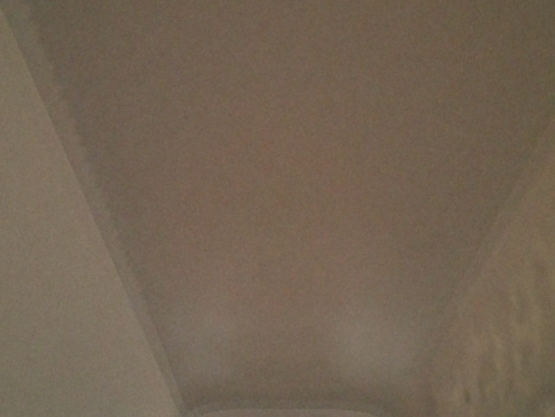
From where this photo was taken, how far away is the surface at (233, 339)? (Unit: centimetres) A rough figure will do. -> 11
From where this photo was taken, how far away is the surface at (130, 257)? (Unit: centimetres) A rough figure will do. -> 8
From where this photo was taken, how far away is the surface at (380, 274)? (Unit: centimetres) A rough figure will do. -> 9
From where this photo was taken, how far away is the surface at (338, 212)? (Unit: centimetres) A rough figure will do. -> 8
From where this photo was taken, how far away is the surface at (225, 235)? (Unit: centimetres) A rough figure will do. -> 8
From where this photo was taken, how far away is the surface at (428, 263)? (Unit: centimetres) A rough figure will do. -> 9
